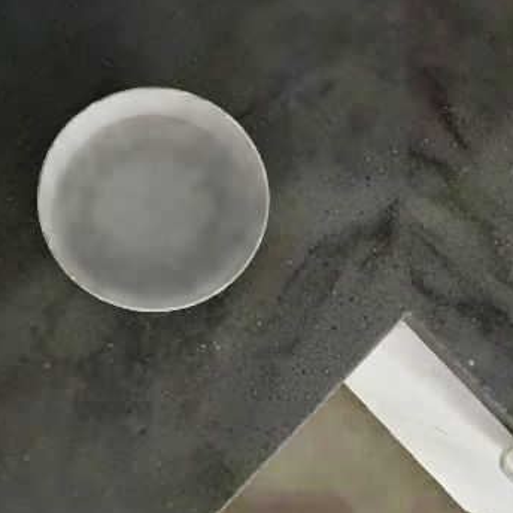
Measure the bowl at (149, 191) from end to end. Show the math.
Physical size: about 17.2 cm
Edges: (37, 199), (269, 199)
Size in pixels = 269 - 37 = 232 px
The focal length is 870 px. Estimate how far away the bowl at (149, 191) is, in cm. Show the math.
Distance from the camera = focal length * physical size / size in pixels = 870 * 17.2 / 232 = 64.5 cm
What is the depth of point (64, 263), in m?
0.634
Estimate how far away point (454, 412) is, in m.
1.027
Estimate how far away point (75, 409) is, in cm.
67.5
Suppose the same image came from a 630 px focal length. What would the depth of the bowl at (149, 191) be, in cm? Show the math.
Distance from the camera = focal length * physical size / size in pixels = 630 * 17.2 / 232 = 46.7 cm
